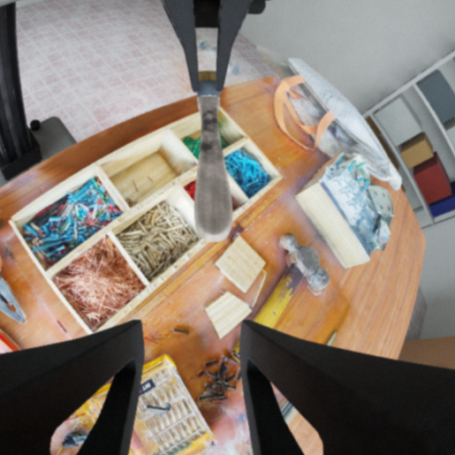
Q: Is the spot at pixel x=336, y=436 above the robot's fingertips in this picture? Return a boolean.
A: False.
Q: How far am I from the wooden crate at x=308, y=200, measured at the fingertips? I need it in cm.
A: My estimate: 38.5 centimetres.
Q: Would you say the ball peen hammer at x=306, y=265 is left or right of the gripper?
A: That's right.
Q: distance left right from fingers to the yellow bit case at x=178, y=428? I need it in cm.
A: 1.7 centimetres left or so.
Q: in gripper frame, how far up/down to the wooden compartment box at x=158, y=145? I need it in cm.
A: Move the gripper 9.8 centimetres up.
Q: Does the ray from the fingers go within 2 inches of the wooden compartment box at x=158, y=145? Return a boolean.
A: false
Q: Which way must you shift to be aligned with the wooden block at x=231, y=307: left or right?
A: Right, as far as I can tell.
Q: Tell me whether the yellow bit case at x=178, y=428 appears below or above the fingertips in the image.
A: In the image, the yellow bit case at x=178, y=428 is below the fingertips.
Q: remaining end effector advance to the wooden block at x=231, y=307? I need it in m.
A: I'd say 0.213 metres.
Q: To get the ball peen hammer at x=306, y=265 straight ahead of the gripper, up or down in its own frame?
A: It's down.
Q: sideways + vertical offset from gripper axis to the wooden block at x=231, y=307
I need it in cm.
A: Shift 4.6 centimetres right and 9.9 centimetres down.
